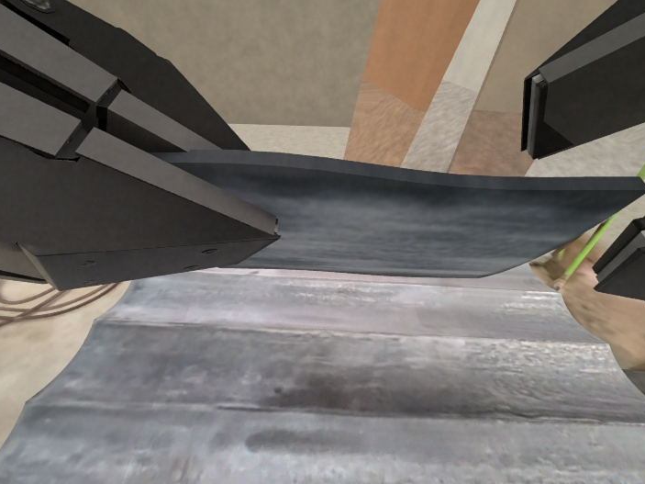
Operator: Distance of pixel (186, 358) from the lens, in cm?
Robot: 17.8 cm
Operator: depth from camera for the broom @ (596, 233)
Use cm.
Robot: 94.8 cm
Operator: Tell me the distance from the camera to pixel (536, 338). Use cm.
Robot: 21.0 cm
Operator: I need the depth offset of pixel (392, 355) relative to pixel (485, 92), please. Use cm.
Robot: -50.8 cm
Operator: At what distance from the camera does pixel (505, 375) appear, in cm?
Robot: 18.9 cm
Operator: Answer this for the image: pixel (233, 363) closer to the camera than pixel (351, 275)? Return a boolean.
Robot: true
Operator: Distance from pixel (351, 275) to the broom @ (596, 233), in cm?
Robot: 133.6 cm
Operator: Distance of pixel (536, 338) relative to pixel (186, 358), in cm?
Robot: 32.5 cm
